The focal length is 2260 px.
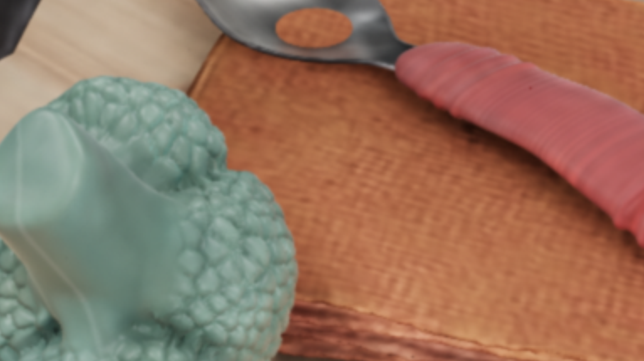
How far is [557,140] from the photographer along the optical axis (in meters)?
0.347

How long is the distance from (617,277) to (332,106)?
0.203 ft

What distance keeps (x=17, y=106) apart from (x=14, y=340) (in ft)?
0.279

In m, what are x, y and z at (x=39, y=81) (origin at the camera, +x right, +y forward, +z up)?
(-0.049, 0.396, 0.017)

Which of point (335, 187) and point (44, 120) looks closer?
point (44, 120)

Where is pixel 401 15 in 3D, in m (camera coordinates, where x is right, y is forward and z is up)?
(0.014, 0.399, 0.029)

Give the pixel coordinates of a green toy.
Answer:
[123, 308]

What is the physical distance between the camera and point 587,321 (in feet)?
1.077

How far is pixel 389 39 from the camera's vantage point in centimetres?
38.7

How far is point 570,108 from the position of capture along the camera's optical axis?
35.3 cm

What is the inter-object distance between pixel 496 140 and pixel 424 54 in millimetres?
19

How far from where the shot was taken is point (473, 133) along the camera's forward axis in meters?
0.368

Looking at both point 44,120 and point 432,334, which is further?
point 432,334

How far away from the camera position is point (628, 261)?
13.42 inches

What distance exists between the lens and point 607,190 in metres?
0.340

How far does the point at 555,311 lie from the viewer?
33.0cm

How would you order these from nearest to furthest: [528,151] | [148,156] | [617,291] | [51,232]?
[51,232], [148,156], [617,291], [528,151]

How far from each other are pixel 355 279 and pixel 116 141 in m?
0.044
